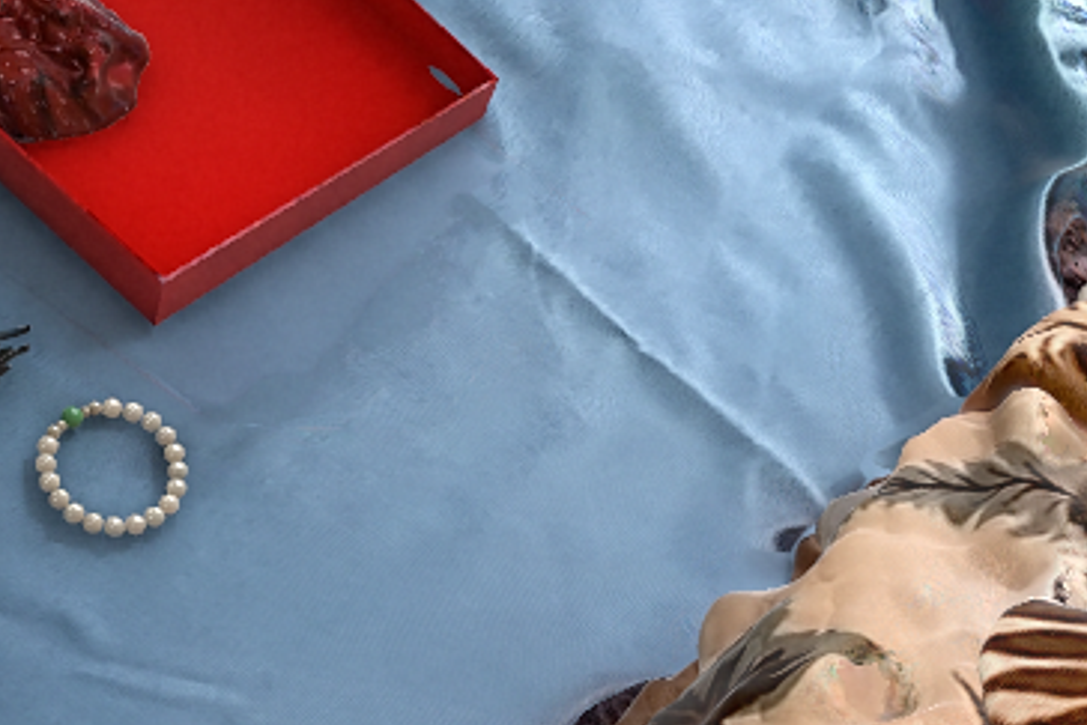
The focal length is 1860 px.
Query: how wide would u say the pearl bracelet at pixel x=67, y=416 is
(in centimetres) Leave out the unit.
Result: 6.7
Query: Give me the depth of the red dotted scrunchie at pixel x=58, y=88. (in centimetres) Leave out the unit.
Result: 92.2
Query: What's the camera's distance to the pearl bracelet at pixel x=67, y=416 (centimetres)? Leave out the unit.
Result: 87.2
